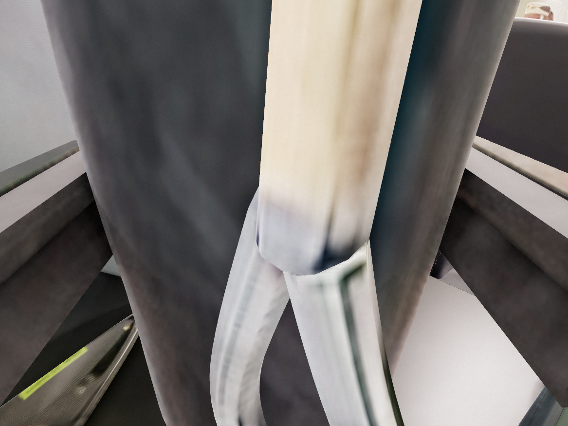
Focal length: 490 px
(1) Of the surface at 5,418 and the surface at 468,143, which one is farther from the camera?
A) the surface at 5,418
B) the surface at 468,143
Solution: A) the surface at 5,418
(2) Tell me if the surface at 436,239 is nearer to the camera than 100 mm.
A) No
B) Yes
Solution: B) Yes
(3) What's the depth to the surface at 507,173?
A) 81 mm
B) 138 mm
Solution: A) 81 mm
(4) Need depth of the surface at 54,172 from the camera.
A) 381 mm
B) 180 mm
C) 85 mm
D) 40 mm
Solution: C) 85 mm
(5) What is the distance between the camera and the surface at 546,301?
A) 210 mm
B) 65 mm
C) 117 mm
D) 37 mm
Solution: B) 65 mm
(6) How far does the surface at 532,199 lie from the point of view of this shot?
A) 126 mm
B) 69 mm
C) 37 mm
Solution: B) 69 mm
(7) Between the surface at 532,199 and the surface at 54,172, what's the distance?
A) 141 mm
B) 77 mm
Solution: B) 77 mm
